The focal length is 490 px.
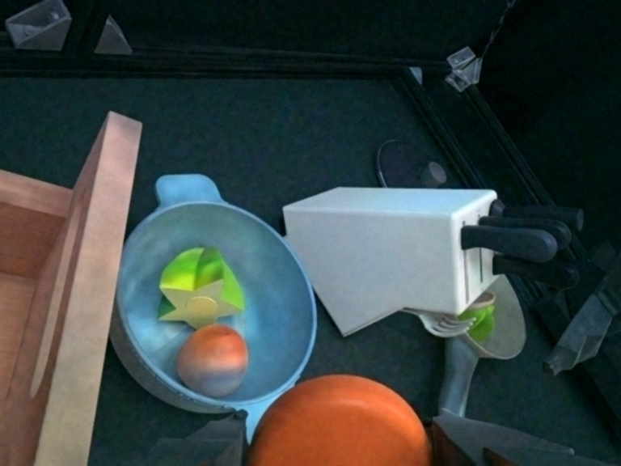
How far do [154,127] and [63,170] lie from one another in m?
0.082

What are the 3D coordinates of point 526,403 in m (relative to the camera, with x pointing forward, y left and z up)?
(0.480, -0.210, -0.166)

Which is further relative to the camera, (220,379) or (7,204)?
(220,379)

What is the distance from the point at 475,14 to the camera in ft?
2.152

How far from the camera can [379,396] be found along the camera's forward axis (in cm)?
9.3

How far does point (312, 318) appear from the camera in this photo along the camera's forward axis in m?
0.297

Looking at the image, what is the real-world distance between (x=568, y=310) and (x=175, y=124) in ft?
1.479

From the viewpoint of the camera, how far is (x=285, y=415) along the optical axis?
9.2 centimetres

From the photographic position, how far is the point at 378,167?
0.511 meters

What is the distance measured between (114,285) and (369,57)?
0.514m

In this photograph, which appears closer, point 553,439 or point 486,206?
point 486,206

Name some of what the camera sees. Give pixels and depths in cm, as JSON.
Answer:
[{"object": "green vegetable", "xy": [193, 271], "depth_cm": 28.9}, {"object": "toy knife", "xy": [538, 247], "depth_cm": 26.6}, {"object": "white box", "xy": [386, 228], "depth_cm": 32.0}, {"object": "toy fork", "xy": [458, 326], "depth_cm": 32.3}]

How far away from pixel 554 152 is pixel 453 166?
0.762ft

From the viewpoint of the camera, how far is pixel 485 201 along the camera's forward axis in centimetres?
32.4

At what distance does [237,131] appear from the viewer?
0.420 meters

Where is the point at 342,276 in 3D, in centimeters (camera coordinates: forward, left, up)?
(35.4, -2.3, -3.1)

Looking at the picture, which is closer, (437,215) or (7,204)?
(7,204)

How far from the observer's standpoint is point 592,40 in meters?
0.658
